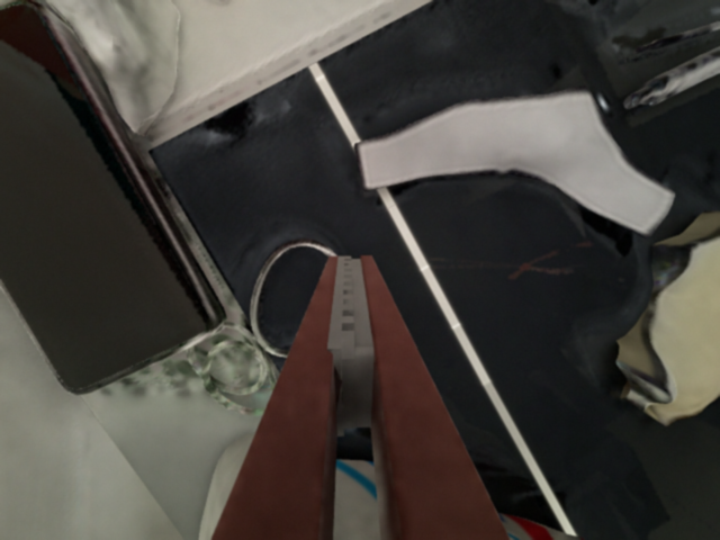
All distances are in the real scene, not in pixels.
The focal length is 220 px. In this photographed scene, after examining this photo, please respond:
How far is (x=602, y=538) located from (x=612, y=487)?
0.099ft

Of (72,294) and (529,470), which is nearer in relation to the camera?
(72,294)

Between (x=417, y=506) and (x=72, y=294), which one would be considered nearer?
(x=417, y=506)

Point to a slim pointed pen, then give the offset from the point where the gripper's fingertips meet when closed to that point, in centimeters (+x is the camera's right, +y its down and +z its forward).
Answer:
[675, 82], offset (15.2, -9.3, 3.1)

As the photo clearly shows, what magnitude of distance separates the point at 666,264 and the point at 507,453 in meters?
0.128

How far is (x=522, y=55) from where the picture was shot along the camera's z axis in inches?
4.40

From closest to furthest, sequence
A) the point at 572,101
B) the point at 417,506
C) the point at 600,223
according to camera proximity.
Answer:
1. the point at 417,506
2. the point at 572,101
3. the point at 600,223

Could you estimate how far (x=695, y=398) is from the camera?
105 millimetres

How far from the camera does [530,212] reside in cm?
11.6

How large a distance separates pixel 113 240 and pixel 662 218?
24.3 centimetres

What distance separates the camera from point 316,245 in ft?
0.352

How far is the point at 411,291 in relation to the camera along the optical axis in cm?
11.4

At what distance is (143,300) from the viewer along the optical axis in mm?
98

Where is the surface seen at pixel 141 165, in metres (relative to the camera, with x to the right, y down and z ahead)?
(-0.100, -0.048, 0.102)

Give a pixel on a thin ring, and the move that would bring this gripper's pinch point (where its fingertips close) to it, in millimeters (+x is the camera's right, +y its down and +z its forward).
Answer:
(261, 339), offset (-44, 29, 33)

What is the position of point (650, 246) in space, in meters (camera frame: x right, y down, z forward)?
(0.156, -0.012, 0.120)

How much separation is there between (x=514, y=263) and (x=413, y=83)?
0.104 m

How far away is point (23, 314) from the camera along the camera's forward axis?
9.6 cm

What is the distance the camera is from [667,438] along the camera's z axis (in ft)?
0.411
